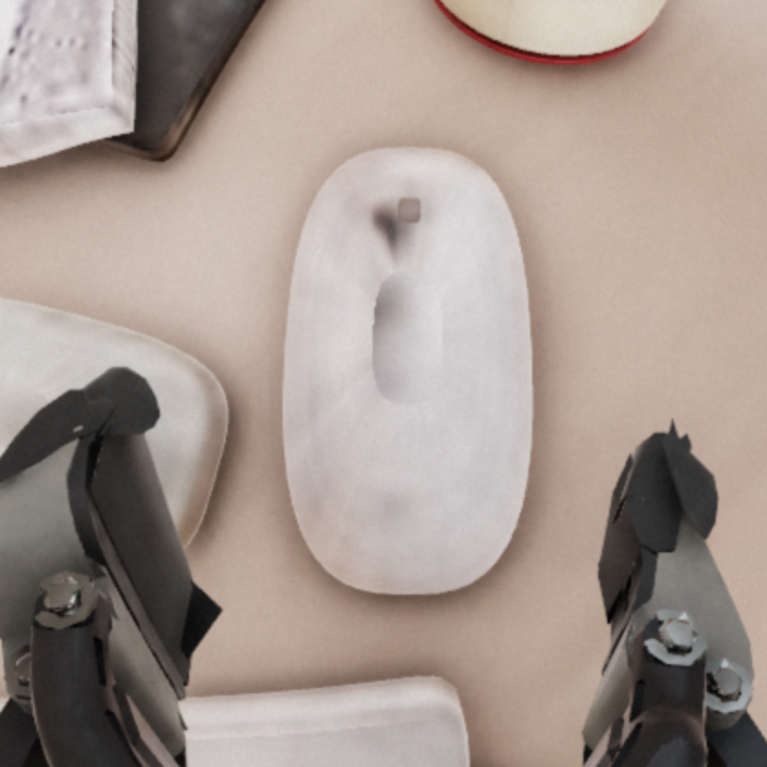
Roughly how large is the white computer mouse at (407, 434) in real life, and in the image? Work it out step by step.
True size ≈ 12.6 cm
Opposite edges: (407, 147), (407, 594)
Size in the image = 594 - 147 = 447 px
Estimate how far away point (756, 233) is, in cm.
20.8
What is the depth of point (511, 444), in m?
0.166
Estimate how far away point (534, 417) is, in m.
0.198
